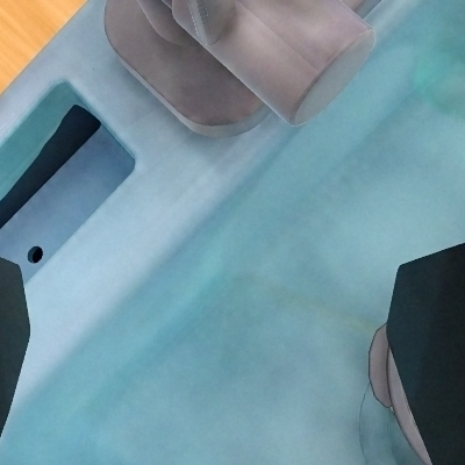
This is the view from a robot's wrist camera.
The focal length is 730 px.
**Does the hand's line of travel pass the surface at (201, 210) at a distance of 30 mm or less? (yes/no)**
no

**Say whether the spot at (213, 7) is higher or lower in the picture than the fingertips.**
higher

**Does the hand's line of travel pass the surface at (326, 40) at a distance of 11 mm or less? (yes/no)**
no

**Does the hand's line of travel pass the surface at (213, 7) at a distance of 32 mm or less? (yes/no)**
yes

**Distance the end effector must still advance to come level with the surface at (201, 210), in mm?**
91 mm

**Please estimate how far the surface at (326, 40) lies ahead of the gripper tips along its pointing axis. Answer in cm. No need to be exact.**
6 cm

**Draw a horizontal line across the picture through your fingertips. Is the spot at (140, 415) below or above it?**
below

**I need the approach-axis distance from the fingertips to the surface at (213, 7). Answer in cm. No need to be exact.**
6 cm

